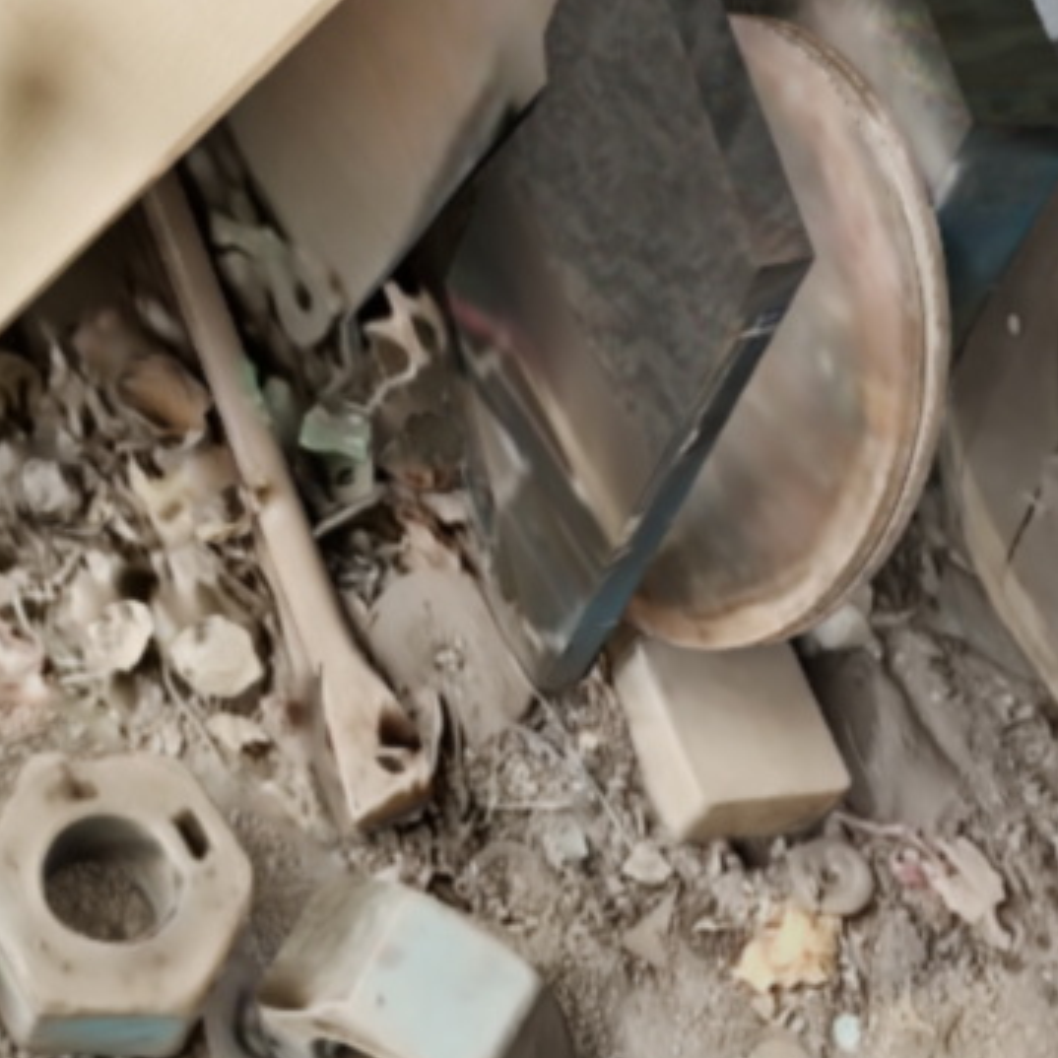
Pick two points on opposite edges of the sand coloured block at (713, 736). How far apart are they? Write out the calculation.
Physical size ≈ 13.0 cm
Edges: (638, 758), (818, 707)
Apparent size = √((818 − 638)² + (758 − 707)²) = 187 px
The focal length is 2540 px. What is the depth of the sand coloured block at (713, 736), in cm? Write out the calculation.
Depth = focal length × physical size ÷ apparent size = 2540 × 13.0 ÷ 187 = 176.6 cm
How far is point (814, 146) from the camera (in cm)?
153.6
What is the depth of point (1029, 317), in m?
1.925
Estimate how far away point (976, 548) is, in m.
1.822
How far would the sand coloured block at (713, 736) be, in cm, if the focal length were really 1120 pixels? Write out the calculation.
Depth = focal length × physical size ÷ apparent size = 1120 × 13.0 ÷ 187 = 77.9 cm
